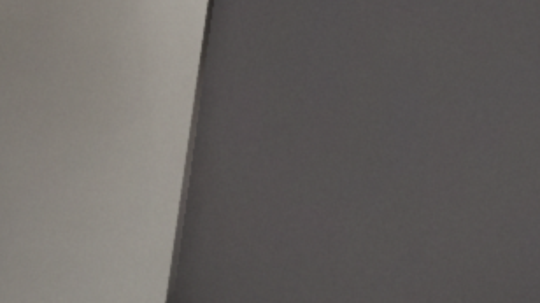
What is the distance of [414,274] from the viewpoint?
5.99 inches

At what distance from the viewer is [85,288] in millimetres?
277

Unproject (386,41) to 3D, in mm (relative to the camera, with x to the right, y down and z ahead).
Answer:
(18, -17, 180)

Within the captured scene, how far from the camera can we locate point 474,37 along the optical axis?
0.588 ft

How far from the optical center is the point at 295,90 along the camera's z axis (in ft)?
0.57

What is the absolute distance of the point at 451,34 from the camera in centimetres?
18.0

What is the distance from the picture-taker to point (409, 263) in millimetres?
153

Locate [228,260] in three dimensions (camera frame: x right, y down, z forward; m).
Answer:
(-0.005, 0.015, 0.156)

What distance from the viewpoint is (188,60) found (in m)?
0.32

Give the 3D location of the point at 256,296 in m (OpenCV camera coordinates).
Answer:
(-0.002, 0.019, 0.152)

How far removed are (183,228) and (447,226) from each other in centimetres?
3.7

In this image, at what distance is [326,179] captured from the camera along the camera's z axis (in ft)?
0.54

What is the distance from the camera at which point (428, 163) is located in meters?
0.16

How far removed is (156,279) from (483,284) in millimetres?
138

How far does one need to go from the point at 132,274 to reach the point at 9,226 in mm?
35
